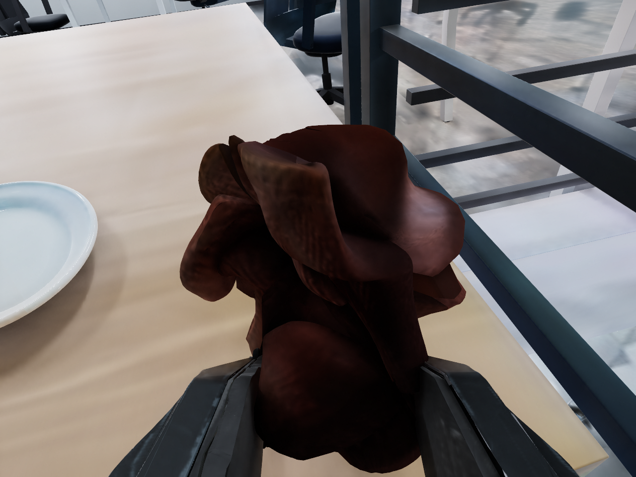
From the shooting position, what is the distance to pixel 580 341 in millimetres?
313

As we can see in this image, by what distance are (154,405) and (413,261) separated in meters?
0.132

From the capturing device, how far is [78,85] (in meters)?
0.543

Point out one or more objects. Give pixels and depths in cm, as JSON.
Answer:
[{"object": "dark metal railing", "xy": [606, 150], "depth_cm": 22.3}]

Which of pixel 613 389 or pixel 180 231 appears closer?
pixel 180 231

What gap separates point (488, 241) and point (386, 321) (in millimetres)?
393

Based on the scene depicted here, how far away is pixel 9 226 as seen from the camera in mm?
265

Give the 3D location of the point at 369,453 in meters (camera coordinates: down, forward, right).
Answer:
(0.046, 0.077, 0.011)

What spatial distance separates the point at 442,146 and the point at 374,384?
1.897m

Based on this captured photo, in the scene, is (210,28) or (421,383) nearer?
(421,383)

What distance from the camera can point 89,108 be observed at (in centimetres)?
46.1

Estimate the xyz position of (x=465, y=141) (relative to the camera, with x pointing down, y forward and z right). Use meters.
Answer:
(-0.488, 1.817, 0.744)

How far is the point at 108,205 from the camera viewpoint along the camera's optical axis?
28.5 centimetres

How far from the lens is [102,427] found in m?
0.154

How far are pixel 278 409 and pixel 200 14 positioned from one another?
43.33 inches

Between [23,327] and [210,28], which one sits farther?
[210,28]

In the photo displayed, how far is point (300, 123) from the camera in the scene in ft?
1.214

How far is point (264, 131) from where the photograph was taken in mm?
363
